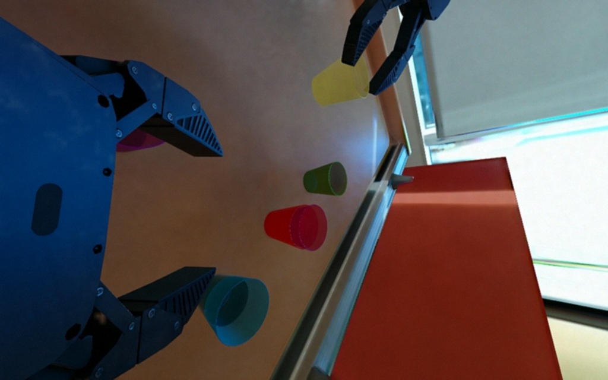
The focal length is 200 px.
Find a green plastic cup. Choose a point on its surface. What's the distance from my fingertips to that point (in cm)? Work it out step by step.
Where the fingertips would meet: at (213, 210), depth: about 19.8 cm
Green plastic cup: at (336, 183), depth: about 48.6 cm
Forward = object depth - fingertip depth = 48.6 - 19.8 = 28.8 cm
Right of the fingertips: about 16.5 cm
Down from the fingertips: about -3.5 cm
Straight-line distance = sqrt(forward^2 + right^2 + down^2) = sqrt(28.8^2 + 16.5^2 + (-3.5)^2) = 33.4 cm
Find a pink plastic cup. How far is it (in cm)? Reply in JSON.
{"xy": [312, 216], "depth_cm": 38.1}
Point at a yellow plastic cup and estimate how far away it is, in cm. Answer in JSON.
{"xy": [348, 88], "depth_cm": 32.2}
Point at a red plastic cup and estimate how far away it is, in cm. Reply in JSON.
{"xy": [278, 231], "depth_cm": 34.6}
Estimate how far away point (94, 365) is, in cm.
7.7
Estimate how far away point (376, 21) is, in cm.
27.3
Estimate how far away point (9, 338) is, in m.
0.045
